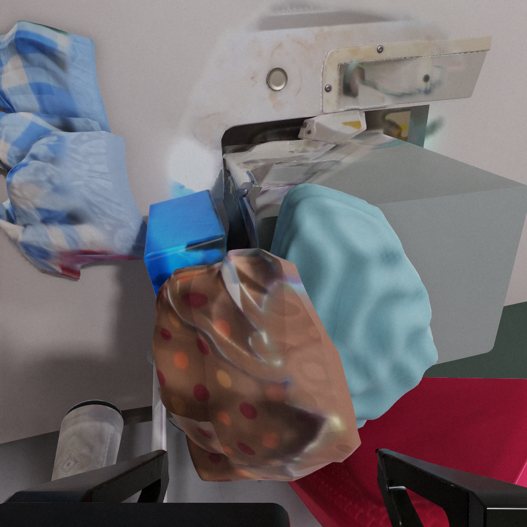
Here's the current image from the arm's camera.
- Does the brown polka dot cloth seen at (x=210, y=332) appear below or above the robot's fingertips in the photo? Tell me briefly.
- In the photo, the brown polka dot cloth seen at (x=210, y=332) is above the robot's fingertips.
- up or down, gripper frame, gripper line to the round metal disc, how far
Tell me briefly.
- Just 28.4 centimeters up.
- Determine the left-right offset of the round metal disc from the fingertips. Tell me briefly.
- Best guess: 0.9 centimeters to the right.
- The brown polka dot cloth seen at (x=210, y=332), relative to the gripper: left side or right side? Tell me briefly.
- Left.
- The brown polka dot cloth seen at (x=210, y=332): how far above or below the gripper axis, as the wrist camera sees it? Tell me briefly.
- Just 4.5 centimeters up.
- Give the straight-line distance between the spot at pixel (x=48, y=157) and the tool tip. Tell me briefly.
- 30.4 centimeters, roughly.
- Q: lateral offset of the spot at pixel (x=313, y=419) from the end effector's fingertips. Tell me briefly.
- About 2.3 centimeters to the right.
